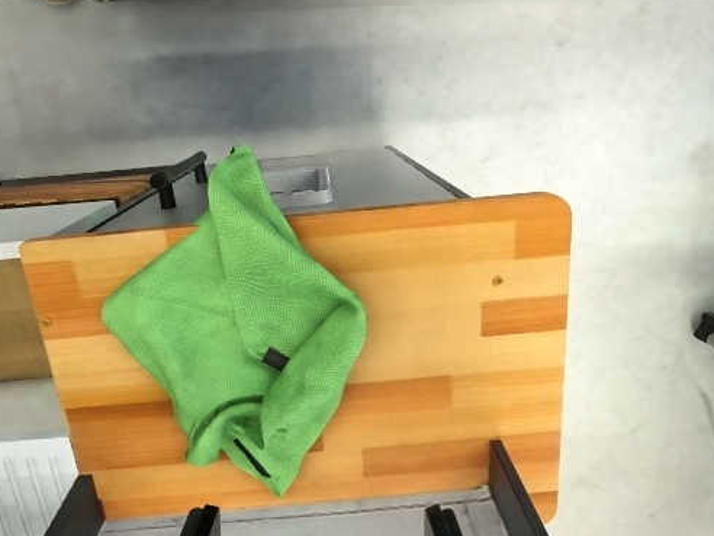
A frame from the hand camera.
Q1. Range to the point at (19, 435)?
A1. About 405 millimeters.

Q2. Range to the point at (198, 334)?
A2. About 375 millimeters.

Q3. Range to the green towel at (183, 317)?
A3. About 372 millimeters.

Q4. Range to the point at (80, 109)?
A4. About 845 millimeters.

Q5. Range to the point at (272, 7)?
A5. About 821 millimeters.

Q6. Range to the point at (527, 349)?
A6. About 406 millimeters.

